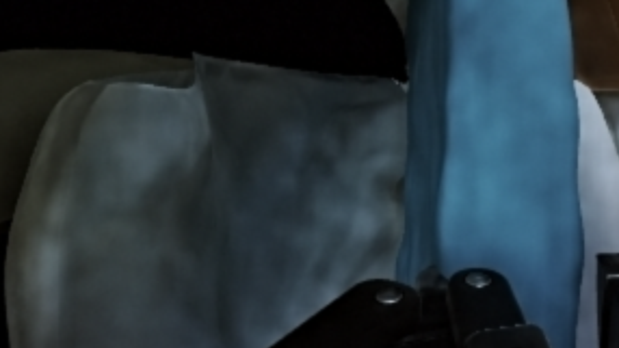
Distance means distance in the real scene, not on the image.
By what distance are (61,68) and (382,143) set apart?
0.130 meters

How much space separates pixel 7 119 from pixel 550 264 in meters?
0.125

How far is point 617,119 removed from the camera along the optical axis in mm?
335

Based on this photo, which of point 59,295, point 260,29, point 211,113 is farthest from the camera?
point 260,29

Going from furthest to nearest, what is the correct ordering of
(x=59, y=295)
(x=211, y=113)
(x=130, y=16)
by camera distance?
(x=130, y=16) → (x=211, y=113) → (x=59, y=295)

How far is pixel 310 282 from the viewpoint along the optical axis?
0.273m

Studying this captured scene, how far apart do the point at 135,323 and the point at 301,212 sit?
10.0 cm

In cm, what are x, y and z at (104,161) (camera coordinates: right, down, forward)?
(-4.1, -0.3, 14.9)

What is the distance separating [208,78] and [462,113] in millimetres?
86

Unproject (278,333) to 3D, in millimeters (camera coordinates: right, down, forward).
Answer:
(-10, 61, 266)

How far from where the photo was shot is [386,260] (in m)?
0.296

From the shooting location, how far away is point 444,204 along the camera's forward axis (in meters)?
0.133

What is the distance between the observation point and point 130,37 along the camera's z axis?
0.209 meters

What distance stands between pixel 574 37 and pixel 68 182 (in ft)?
0.813

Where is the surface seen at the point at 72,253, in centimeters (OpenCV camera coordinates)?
(-4.6, 1.6, 14.9)

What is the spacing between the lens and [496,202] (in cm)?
12.9

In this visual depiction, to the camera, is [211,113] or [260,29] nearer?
[211,113]

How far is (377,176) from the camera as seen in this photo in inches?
11.08

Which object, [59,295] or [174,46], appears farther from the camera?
[174,46]

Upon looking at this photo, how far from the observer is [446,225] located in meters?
0.132

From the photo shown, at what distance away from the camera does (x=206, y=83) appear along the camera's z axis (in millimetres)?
193

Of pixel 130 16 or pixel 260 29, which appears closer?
pixel 260 29
